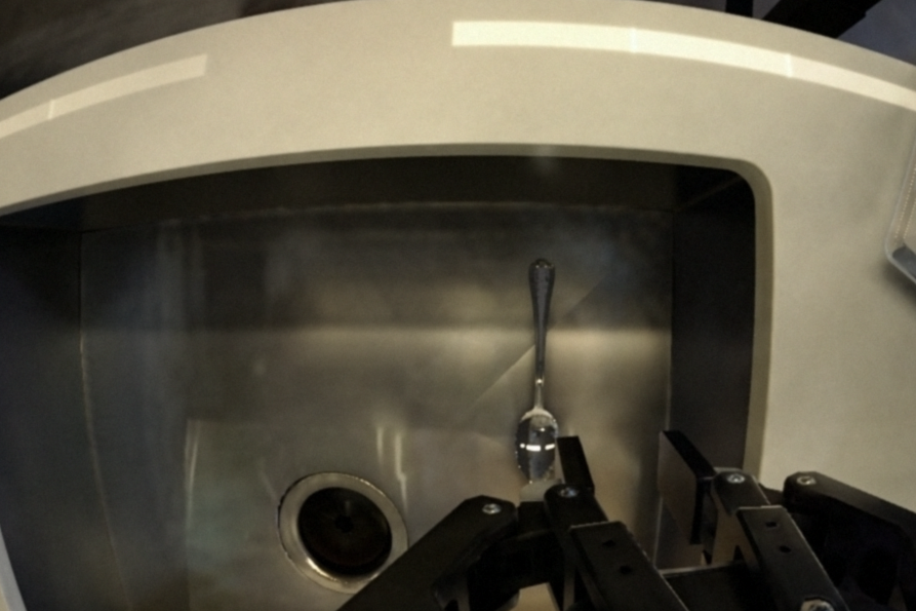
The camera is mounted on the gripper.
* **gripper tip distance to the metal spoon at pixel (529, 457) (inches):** 9.4
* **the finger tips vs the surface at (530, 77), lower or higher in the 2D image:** lower
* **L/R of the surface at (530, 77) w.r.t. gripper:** left
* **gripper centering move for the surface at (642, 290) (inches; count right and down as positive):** 2.7, -1.3
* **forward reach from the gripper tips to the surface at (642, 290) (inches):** 9.5
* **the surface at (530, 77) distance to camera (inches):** 8.7
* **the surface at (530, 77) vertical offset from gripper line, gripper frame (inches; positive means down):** -5.9
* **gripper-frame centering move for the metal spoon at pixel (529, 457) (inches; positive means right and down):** -0.8, 3.7
